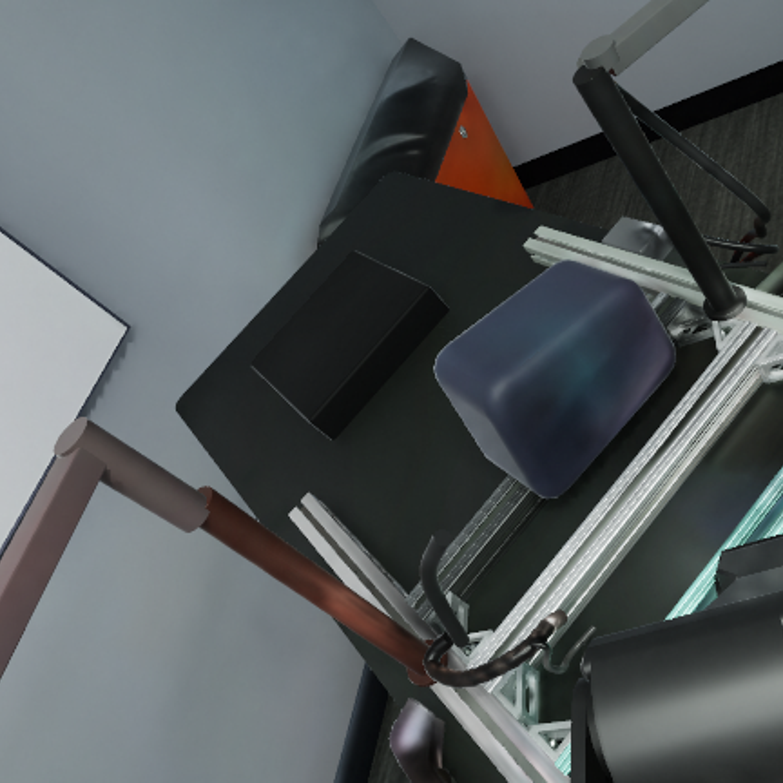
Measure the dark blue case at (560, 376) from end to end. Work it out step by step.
Real size ≈ 21.5 cm
Opposite edges: (474, 441), (652, 308)
Size in the image = √((652 − 474)² + (441 − 308)²) = 222 px
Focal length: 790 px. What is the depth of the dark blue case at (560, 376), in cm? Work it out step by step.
Distance from the camera = focal length × real size / size in the image = 790 × 21.5 / 222 = 76.5 cm
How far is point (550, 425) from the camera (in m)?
0.73
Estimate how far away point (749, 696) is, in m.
0.21
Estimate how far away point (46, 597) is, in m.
1.20
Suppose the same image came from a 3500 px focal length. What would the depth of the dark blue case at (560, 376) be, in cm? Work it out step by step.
Distance from the camera = focal length × real size / size in the image = 3500 × 21.5 / 222 = 339.0 cm
